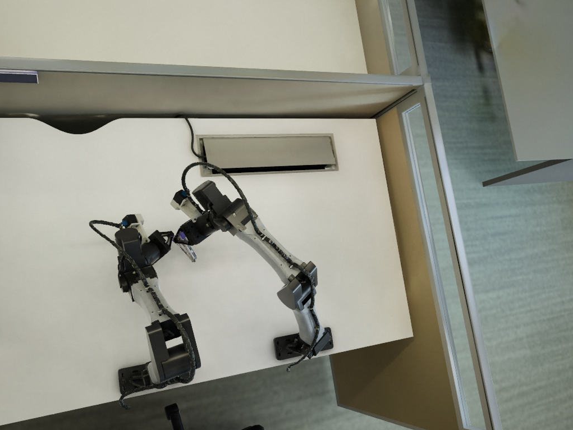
**Question:** camera to the surface at (x=147, y=129) distance pls
A rough figure will do.
**Answer:** In camera coordinates, the surface at (x=147, y=129) has a depth of 1.5 metres.

**Question:** From the surface at (x=229, y=219), how far is the surface at (x=52, y=387)? A rough figure will do.
**Answer:** From the surface at (x=229, y=219) to the surface at (x=52, y=387) it is 0.7 metres.

**Question:** Taking the surface at (x=229, y=219) as the reference, how far behind it is the surface at (x=232, y=257) in depth? A rough figure will do.
**Answer:** In this image, the surface at (x=232, y=257) is behind the surface at (x=229, y=219) by roughly 0.3 metres.

**Question:** How much distance separates the camera from the surface at (x=52, y=387)? A rough figure will do.
**Answer:** Relative to the camera, the surface at (x=52, y=387) sits at a depth of 1.3 metres.

**Question:** Hey, which is nearer the camera, the surface at (x=227, y=53) or the surface at (x=17, y=222)?
**Answer:** Measured from the camera, the closer of the surface at (x=227, y=53) and the surface at (x=17, y=222) is the surface at (x=17, y=222).

**Question:** what depth is the surface at (x=119, y=355) at
A rough figure will do.
**Answer:** The distance between the lens and the surface at (x=119, y=355) is 1.4 metres.

**Question:** Measure how far the surface at (x=119, y=355) and the surface at (x=17, y=222) are from each other. A rough figure will do.
**Answer:** The actual distance between the surface at (x=119, y=355) and the surface at (x=17, y=222) is close to 0.5 metres.

**Question:** how far is it the surface at (x=227, y=53) to the surface at (x=147, y=129)
A rough figure will do.
**Answer:** In the real scene, the surface at (x=227, y=53) and the surface at (x=147, y=129) are separated by 0.4 metres, point to point.

